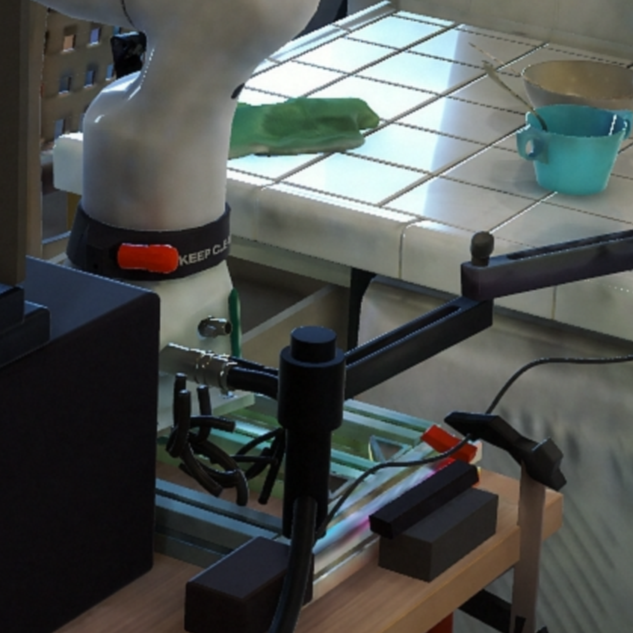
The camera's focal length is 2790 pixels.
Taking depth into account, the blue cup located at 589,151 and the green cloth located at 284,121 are 0.32 meters apart.
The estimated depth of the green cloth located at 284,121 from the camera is 2.77 meters.
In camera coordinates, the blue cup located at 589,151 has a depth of 2.63 meters.
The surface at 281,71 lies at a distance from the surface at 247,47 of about 0.98 meters.
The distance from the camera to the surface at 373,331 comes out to 2.59 meters.
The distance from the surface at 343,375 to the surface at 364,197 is 0.73 meters.
